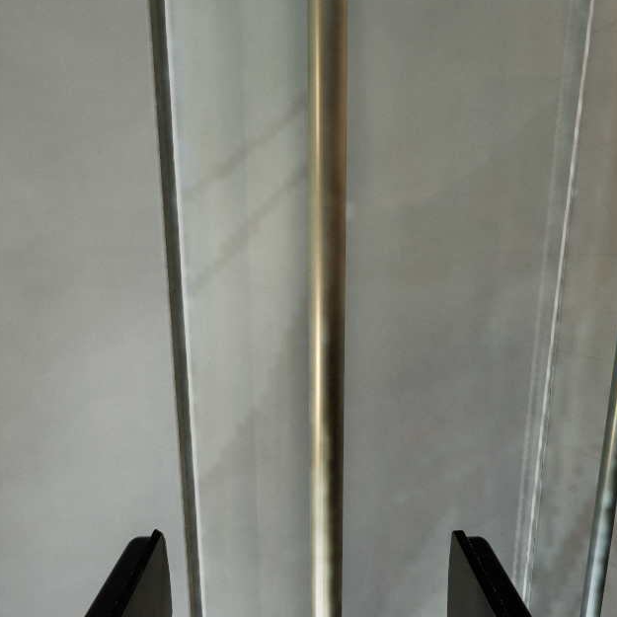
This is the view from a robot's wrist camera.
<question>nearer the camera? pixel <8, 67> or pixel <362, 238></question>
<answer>Looks like pixel <8, 67>.</answer>
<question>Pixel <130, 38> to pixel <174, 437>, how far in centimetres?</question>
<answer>Best guess: 12.7 cm.</answer>
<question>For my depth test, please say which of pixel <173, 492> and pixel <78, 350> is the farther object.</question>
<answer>Pixel <173, 492> is the farther one.</answer>
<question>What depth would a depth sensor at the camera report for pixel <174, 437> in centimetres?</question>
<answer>Somewhere near 13.9 cm.</answer>
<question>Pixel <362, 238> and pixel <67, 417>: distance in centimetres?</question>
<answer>About 12.5 cm apart.</answer>
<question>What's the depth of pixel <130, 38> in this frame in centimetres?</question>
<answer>Pixel <130, 38> sits about 11.5 cm away.</answer>
